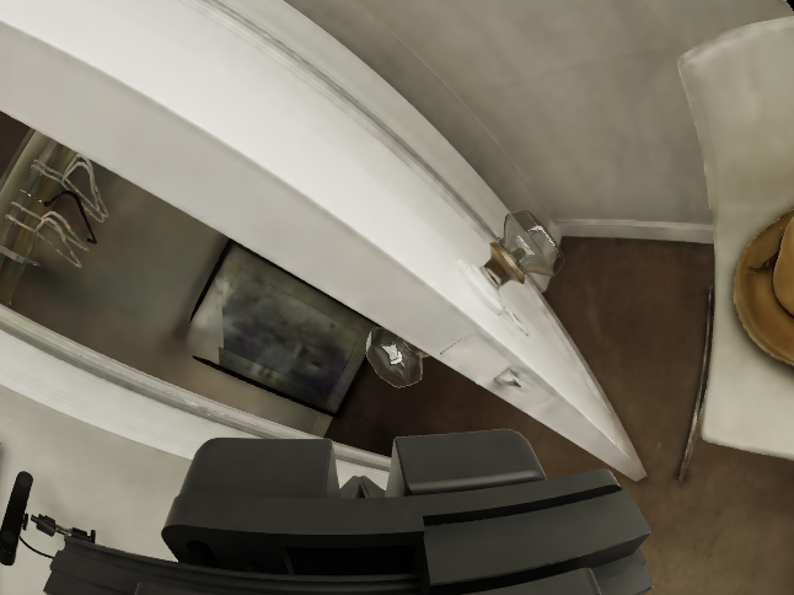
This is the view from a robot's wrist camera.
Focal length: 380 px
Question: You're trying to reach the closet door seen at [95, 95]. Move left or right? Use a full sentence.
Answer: To grasp the closet door seen at [95, 95], the jaws have to slide left.

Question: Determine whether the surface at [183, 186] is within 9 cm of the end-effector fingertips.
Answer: No

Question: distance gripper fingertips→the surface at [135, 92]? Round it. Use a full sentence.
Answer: The distance from the fingertips to the surface at [135, 92] is 17 cm.

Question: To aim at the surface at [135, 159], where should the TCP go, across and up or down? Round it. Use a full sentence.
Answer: Centering the claw on the surface at [135, 159] means moving it 8 cm left and 13 cm up.

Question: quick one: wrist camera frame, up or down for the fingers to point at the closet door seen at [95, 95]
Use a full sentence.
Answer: Pointing the TCP at the closet door seen at [95, 95] means moving it in the image up.

